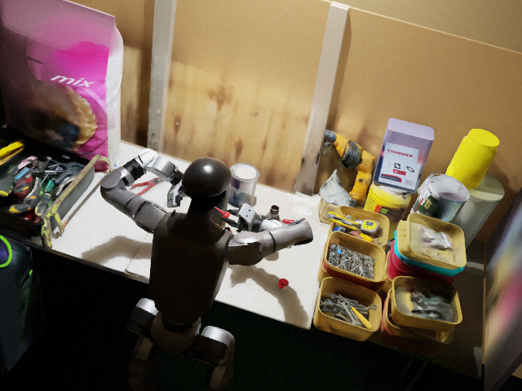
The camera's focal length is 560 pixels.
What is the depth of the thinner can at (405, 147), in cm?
205.6
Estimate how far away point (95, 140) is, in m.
1.987
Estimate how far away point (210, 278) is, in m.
1.491
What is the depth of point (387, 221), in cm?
203.1
